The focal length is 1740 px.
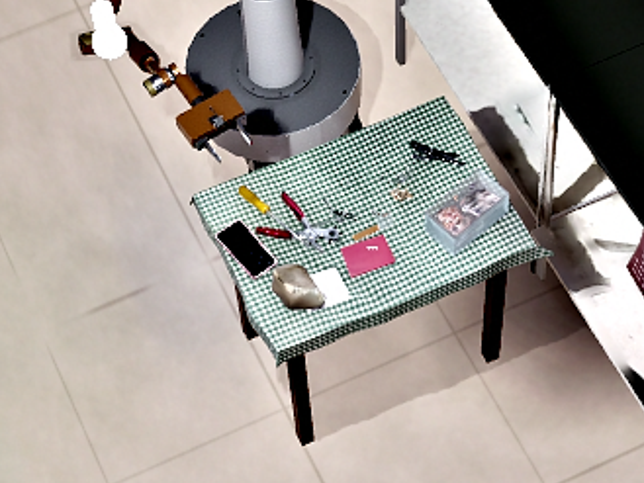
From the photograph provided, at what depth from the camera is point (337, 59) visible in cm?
533.2

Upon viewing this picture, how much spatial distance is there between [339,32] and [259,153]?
0.47m

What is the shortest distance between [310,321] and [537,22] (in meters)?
0.99

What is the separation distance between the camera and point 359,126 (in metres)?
5.45

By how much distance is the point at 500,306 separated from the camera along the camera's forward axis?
4.88 metres

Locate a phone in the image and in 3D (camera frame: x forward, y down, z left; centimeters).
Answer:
(255, 257), at (452.5, 4.1, 17.3)

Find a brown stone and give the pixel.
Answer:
(290,290)

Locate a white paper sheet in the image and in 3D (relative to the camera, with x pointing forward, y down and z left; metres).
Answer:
(337, 294), at (4.467, 0.136, -0.040)

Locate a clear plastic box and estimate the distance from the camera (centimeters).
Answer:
[466, 202], 448.7 centimeters

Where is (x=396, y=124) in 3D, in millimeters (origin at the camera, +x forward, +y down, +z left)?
(4736, -320, -202)

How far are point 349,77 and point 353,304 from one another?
107.0 centimetres

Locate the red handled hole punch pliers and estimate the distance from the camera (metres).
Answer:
(310, 235), 4.543 metres

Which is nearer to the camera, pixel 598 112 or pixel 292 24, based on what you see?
pixel 598 112

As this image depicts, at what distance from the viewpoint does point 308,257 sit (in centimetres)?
453.2

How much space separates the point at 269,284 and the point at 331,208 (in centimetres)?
27.7

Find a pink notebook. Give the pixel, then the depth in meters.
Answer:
[380,259], 4.512 meters

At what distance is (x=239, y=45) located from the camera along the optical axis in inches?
211.69

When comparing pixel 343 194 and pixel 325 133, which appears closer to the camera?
pixel 343 194

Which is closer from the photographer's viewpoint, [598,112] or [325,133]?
[598,112]

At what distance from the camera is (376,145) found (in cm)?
470.3

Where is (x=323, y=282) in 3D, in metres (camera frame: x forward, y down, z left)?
(4.487, 0.106, -0.005)

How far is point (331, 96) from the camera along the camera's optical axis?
17.260ft

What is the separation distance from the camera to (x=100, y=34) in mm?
2880
